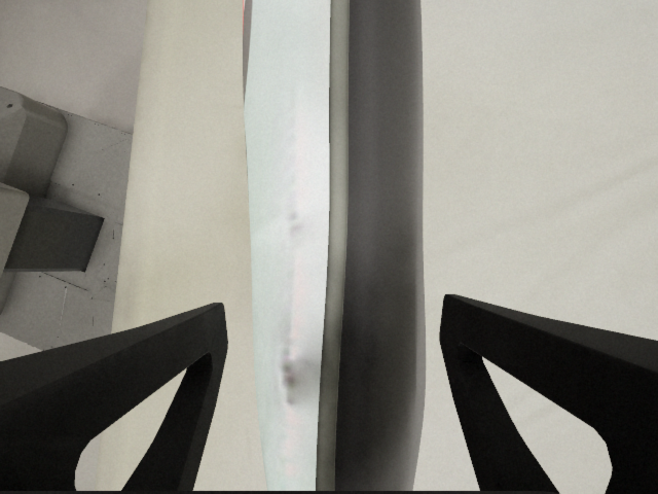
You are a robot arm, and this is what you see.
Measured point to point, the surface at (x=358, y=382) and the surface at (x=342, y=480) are 29 mm apart.
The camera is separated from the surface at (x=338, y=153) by 108 mm.
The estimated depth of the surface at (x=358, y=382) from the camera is 114 mm.
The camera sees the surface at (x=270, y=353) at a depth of 126 mm.
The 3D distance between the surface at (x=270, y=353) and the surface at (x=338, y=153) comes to 65 mm.
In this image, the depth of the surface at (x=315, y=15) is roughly 114 mm.
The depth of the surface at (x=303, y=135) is 115 mm.
